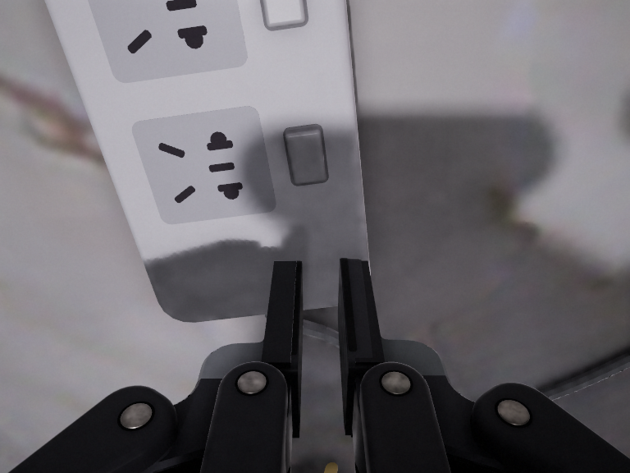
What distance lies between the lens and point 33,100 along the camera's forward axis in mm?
157

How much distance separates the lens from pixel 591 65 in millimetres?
154

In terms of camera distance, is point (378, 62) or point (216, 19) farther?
point (378, 62)

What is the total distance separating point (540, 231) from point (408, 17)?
0.095 meters

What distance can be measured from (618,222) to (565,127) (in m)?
0.047

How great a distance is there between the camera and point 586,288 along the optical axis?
0.653 feet

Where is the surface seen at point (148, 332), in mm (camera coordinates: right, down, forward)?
(-71, 41, 207)

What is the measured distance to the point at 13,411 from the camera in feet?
0.756

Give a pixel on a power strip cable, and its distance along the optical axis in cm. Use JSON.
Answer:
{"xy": [608, 368], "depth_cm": 21.6}

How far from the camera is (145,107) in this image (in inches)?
5.03

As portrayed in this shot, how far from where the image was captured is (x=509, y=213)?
0.180 meters

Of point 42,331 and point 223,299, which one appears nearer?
point 223,299

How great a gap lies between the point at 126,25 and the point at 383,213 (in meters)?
0.104

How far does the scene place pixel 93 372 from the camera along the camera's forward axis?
218 millimetres

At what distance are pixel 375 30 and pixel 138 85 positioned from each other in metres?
0.072

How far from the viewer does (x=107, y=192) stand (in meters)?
0.173

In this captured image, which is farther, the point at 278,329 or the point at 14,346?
the point at 14,346

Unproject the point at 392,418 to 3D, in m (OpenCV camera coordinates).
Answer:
(0.012, 0.029, 0.076)
